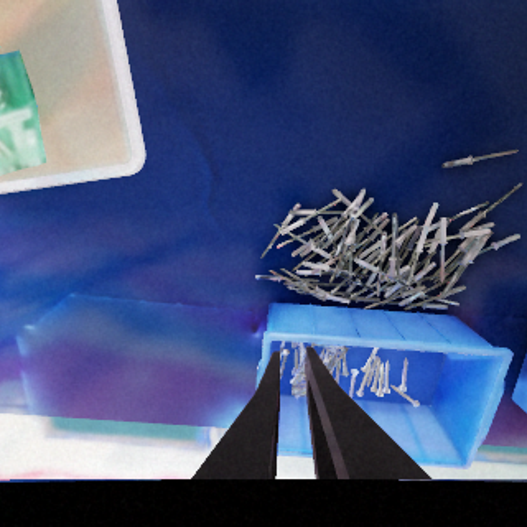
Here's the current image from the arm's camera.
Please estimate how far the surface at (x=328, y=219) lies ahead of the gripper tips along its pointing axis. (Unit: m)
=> 0.084 m.
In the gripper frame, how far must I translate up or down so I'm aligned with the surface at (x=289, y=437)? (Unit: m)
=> 0.097 m down.
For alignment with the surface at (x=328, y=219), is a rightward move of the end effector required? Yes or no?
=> Yes.
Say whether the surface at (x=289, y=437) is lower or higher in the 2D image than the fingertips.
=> Lower.
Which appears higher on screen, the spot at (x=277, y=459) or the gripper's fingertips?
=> The gripper's fingertips.
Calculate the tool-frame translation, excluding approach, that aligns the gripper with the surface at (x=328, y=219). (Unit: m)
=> 0.028 m right, 0.042 m up.
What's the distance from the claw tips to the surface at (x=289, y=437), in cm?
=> 9.8 cm.
